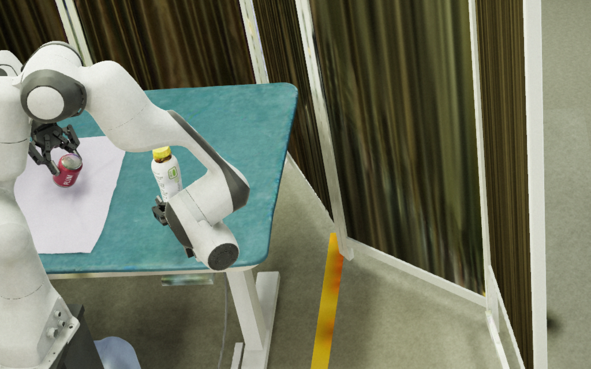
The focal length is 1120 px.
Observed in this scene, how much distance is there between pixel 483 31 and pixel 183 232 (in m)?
0.802

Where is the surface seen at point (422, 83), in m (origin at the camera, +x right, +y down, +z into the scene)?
(0.321, -0.256, 2.830)

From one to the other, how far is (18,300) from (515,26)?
3.816 ft

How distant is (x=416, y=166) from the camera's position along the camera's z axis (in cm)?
304.1

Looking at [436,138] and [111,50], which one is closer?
[436,138]

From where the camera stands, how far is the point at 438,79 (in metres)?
2.782

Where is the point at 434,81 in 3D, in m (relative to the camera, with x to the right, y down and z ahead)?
(0.346, -0.257, 2.797)

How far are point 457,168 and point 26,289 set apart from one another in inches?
46.32

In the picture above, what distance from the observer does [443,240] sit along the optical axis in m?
3.157

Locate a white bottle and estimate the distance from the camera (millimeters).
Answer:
(170,185), 2617 millimeters

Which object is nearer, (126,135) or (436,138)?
(126,135)

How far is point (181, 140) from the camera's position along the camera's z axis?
2212 mm

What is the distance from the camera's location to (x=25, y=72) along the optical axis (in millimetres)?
2111

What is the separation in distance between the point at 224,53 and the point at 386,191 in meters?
0.824

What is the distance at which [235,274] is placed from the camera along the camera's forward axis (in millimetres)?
3057

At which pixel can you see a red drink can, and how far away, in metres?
[74, 166], 2.775 metres

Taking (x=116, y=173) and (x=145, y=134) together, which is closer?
(x=145, y=134)

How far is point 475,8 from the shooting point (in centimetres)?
252.3

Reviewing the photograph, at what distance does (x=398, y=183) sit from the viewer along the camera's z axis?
10.295 ft
